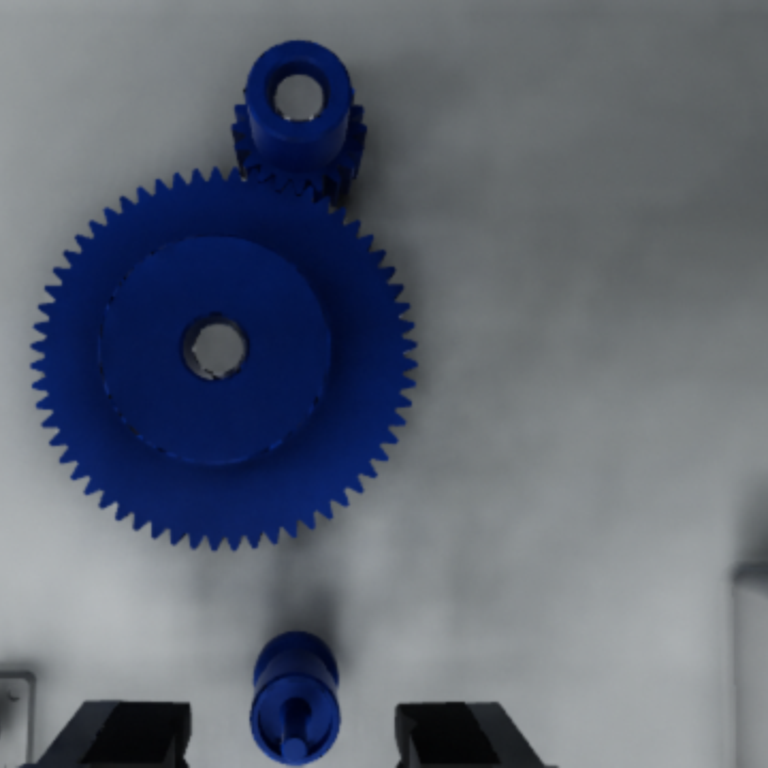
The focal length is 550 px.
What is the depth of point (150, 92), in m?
0.10
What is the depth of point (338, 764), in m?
0.10
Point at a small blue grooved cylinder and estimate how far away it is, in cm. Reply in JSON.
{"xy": [295, 713], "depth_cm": 8.0}
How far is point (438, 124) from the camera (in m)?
0.10
